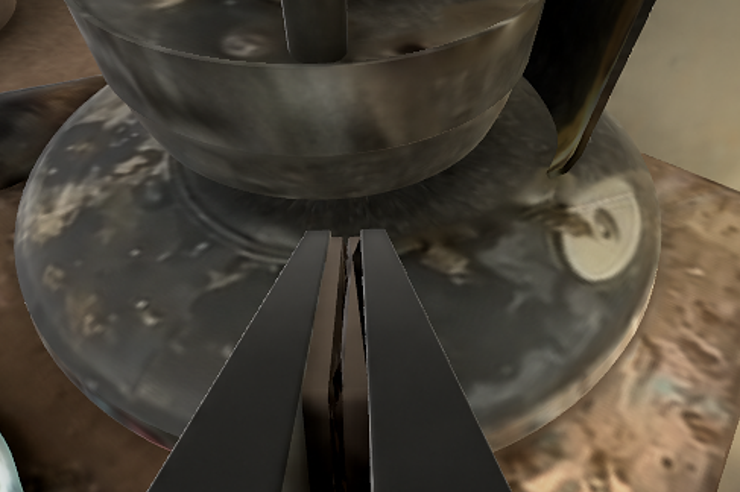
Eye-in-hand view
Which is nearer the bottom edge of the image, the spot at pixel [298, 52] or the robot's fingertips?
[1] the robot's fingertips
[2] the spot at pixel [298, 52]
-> [1]
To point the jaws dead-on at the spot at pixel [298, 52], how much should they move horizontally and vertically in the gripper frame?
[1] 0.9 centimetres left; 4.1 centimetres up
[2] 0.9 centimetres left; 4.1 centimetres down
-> [1]
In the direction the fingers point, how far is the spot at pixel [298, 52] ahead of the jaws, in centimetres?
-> 2.6 centimetres
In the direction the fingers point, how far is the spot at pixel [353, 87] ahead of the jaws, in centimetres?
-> 2.4 centimetres
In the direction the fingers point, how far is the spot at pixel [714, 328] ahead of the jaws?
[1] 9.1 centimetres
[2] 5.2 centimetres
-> [2]
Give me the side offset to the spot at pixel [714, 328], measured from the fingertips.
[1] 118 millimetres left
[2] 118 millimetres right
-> [2]
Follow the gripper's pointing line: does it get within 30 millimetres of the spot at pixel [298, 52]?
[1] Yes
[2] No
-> [2]
